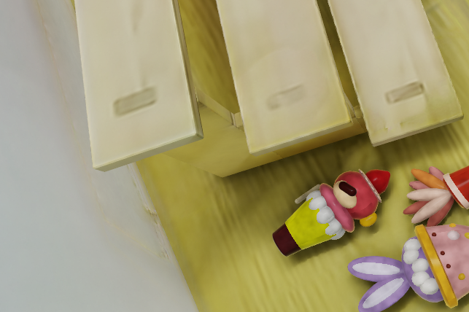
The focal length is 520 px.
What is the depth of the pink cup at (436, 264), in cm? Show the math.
Actual span: about 4.9 cm
Edge pixels: (426, 226), (447, 306)
Span in the image = sqrt((447 - 426)^2 + (306 - 226)^2) = 83 px
Depth = focal length * actual span / span in the image = 520 * 4.9 / 83 = 30.7 cm
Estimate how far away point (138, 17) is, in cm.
27.3
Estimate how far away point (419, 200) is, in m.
0.357
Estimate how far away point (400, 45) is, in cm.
35.0
